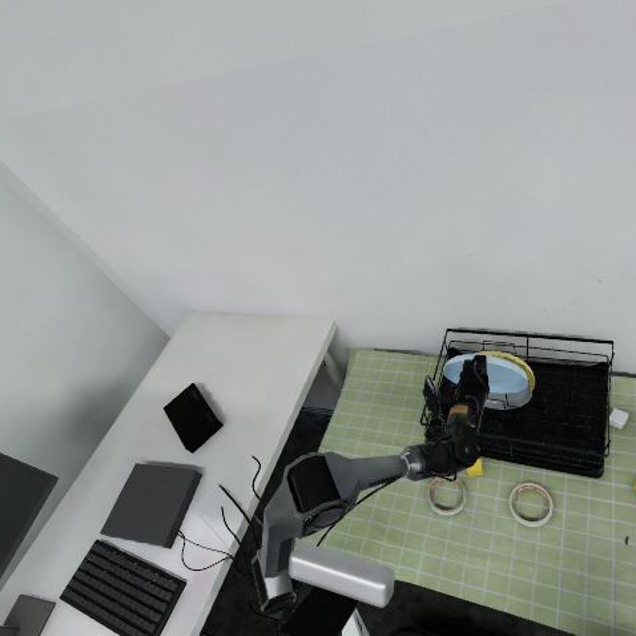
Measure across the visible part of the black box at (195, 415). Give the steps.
True size ≈ 11.9 cm
Edge pixels: (175, 429), (211, 405)
Size in pixels = √((211 - 175)² + (429 - 405)²) = 43 px
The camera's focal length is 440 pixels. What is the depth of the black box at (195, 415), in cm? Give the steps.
Depth = focal length × true size / size in pixels = 440 × 11.9 / 43 = 121.8 cm
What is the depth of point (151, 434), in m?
1.304
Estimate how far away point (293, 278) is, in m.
1.254
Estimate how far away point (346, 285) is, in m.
1.207
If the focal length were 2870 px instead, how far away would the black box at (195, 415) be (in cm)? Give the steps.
Depth = focal length × true size / size in pixels = 2870 × 11.9 / 43 = 794.3 cm
